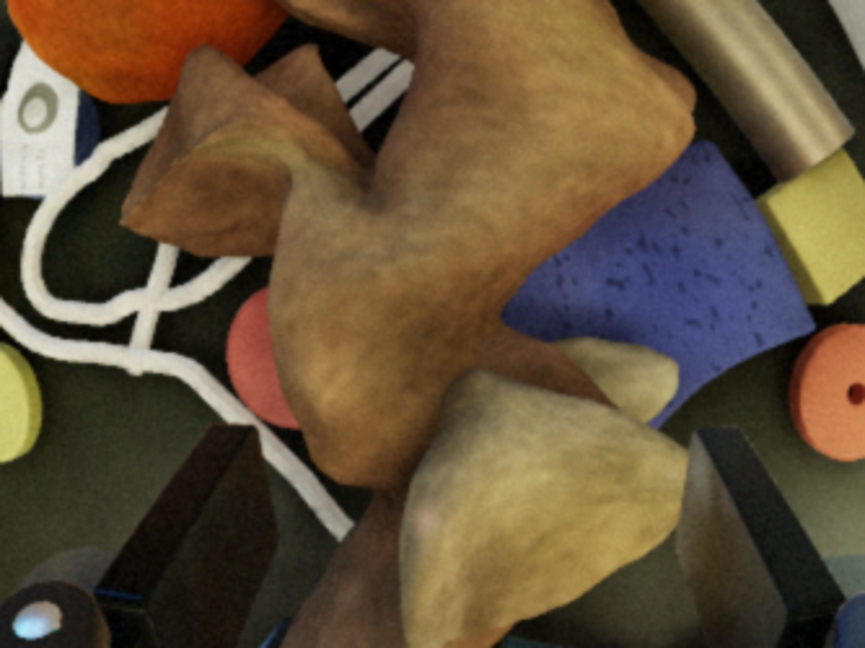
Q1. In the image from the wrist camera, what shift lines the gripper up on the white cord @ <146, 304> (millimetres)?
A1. 96 millimetres to the left, 0 millimetres up.

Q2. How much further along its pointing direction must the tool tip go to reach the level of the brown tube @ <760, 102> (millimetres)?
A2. Around 82 millimetres.

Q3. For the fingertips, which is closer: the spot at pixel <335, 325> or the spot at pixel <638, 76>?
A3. The spot at pixel <335, 325>.

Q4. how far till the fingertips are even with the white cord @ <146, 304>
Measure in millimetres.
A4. Around 80 millimetres.

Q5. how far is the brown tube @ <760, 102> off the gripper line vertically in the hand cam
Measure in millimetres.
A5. 54 millimetres up.

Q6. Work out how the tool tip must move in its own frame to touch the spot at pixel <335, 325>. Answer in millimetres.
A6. 23 millimetres to the left, 16 millimetres up, 17 millimetres forward.

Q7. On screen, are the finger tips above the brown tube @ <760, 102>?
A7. No.

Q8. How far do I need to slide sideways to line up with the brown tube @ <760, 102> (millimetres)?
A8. 70 millimetres to the right.

